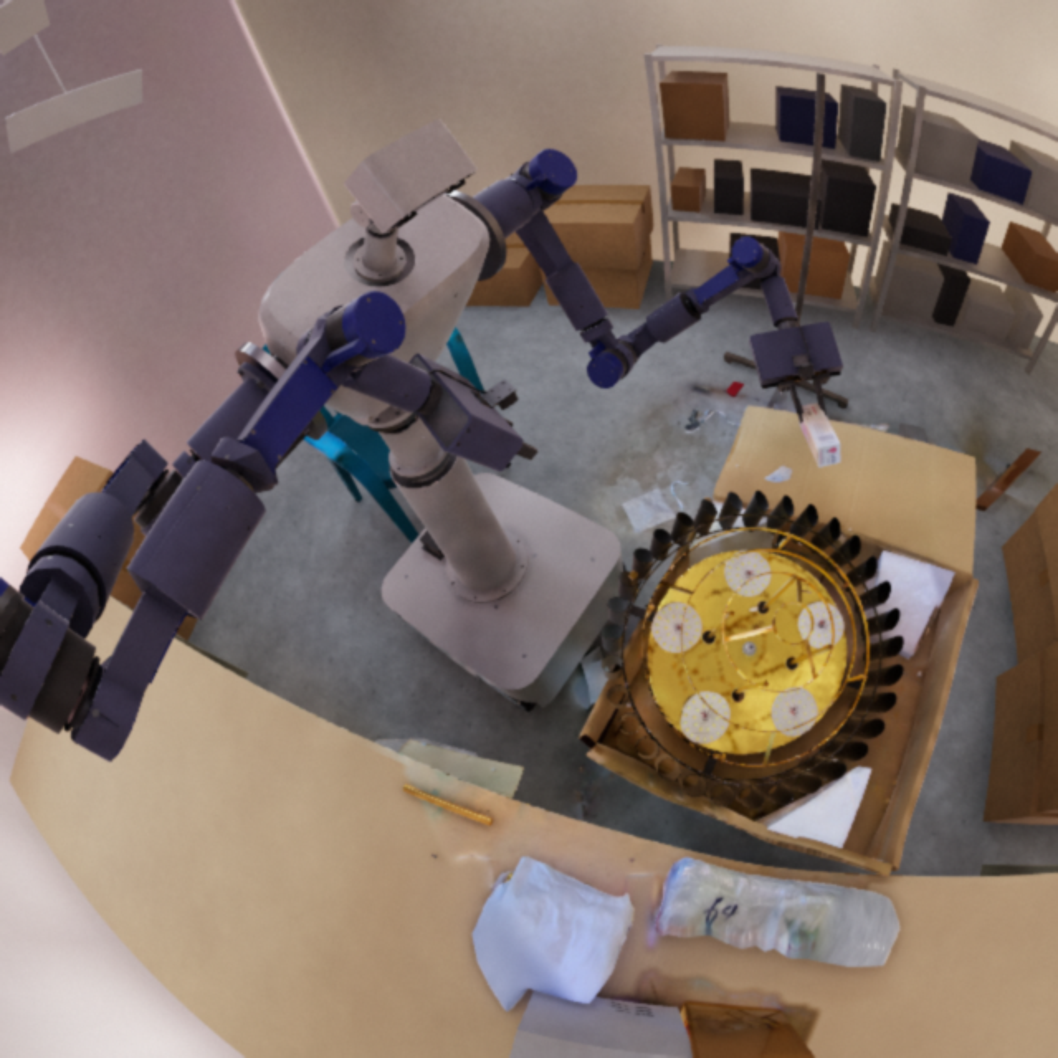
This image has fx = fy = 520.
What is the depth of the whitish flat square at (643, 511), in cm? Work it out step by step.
True size ≈ 15.1 cm
Edges: (629, 518), (666, 502)
Apparent size = √((666 − 629)² + (518 − 502)²) = 40 px
Depth = focal length × true size ÷ apparent size = 520 × 15.1 ÷ 40 = 196.3 cm
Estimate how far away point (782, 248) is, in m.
2.08
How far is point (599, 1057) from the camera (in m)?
0.34
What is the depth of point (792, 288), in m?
2.16
